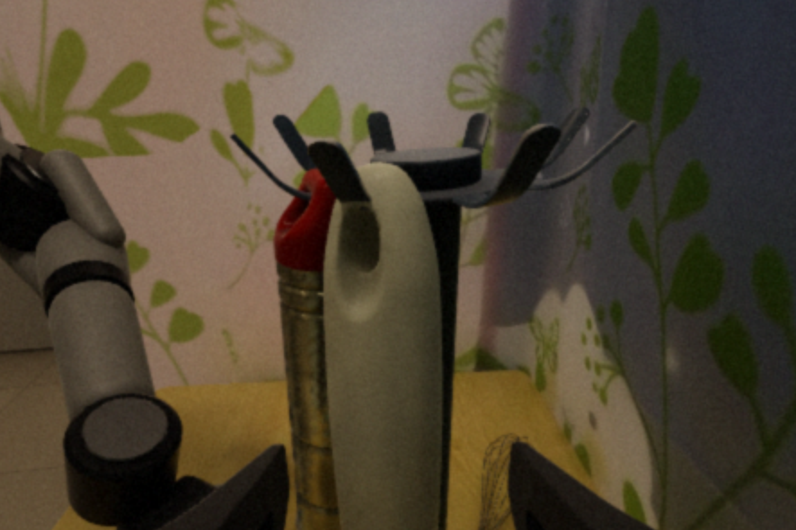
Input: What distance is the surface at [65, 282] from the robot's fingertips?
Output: roughly 0.362 m
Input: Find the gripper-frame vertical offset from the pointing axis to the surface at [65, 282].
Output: 0.052 m down
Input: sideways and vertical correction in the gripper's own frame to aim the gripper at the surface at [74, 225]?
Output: 0.274 m to the left; 0.022 m down
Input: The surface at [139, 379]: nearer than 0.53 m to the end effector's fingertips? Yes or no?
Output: yes
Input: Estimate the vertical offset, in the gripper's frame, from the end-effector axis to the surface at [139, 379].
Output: 0.099 m down
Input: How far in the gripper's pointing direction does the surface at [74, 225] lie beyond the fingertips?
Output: roughly 0.316 m
